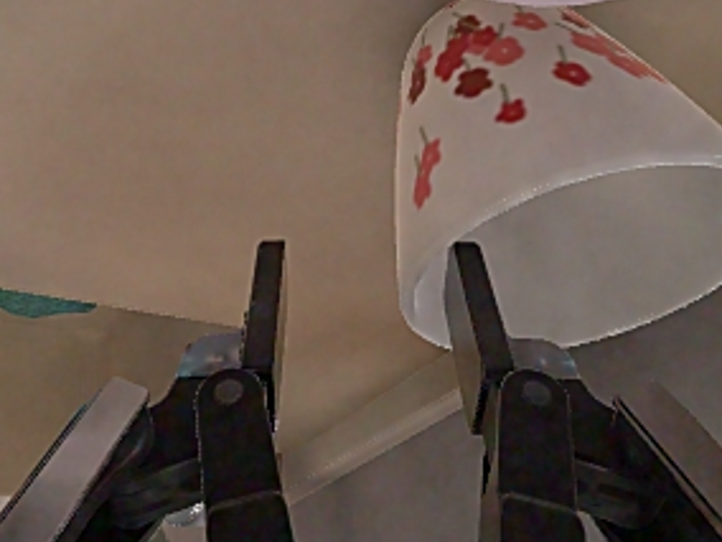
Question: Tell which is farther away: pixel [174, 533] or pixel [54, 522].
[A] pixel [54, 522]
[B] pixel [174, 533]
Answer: [B] pixel [174, 533]

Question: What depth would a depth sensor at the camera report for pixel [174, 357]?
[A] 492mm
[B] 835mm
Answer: [A] 492mm

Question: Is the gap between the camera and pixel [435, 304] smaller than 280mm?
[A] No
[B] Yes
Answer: [B] Yes

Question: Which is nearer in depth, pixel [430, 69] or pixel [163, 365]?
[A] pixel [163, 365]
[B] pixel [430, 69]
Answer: [B] pixel [430, 69]

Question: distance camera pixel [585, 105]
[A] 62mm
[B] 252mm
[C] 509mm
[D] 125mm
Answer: [D] 125mm

